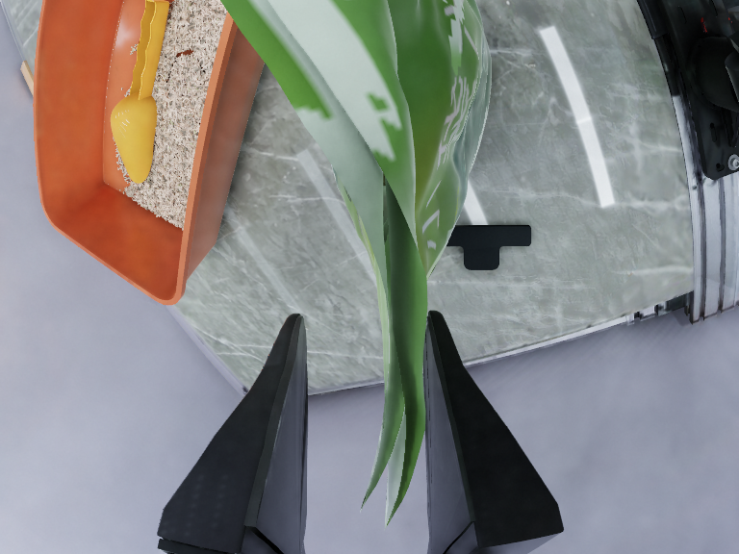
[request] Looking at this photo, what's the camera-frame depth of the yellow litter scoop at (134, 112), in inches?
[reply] Somewhere near 12.4 in.
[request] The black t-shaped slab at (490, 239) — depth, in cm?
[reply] Maybe 34.6 cm.
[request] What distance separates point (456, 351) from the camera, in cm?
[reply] Its depth is about 10.6 cm.
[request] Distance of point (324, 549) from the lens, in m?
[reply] Roughly 0.344 m from the viewpoint.
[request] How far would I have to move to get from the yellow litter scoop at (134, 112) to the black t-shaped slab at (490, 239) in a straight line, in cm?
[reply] About 40.4 cm, straight-line.
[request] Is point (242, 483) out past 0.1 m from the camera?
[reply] nope
